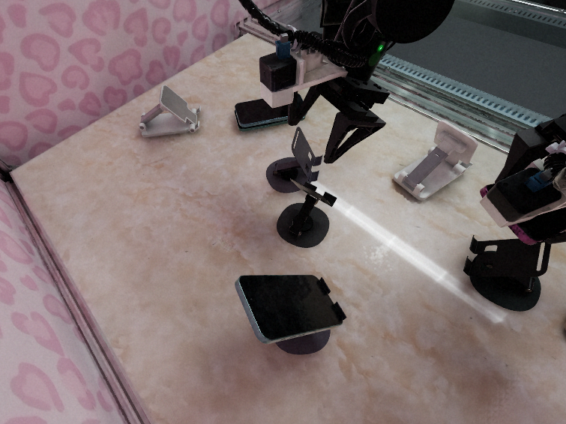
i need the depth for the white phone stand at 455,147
It's 50.2 cm away.

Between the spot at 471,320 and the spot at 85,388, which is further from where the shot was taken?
The farther one is the spot at 471,320.

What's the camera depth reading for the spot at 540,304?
That's 45.1 cm.

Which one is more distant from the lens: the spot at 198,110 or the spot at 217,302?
The spot at 198,110 is the more distant one.

